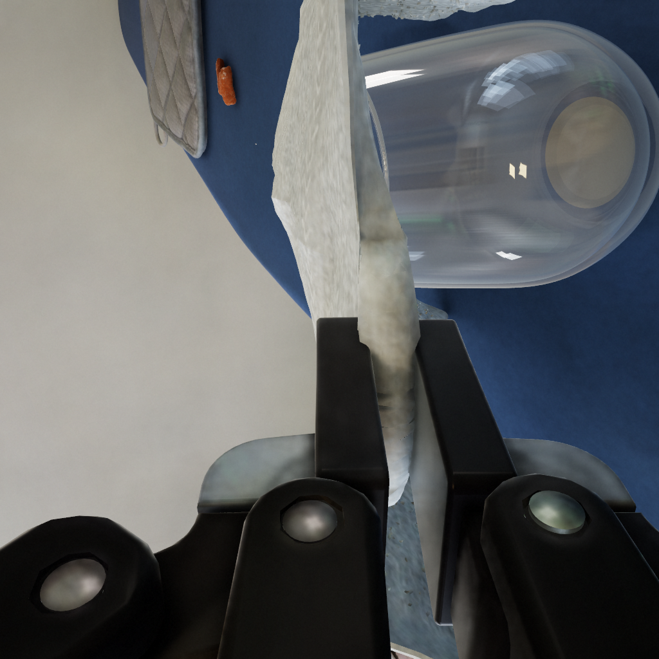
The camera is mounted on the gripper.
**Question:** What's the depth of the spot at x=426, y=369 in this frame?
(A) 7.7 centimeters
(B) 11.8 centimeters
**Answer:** (A)

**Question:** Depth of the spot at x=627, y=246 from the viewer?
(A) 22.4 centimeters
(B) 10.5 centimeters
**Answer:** (A)

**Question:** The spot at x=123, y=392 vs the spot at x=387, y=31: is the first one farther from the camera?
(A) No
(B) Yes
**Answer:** (B)

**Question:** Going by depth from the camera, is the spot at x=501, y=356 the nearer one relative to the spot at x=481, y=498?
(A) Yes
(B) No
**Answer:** (B)

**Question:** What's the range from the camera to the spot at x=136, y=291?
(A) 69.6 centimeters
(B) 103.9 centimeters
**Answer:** (B)

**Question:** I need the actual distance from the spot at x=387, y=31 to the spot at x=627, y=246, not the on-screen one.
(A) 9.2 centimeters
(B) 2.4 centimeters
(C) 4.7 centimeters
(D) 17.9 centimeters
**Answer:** (D)

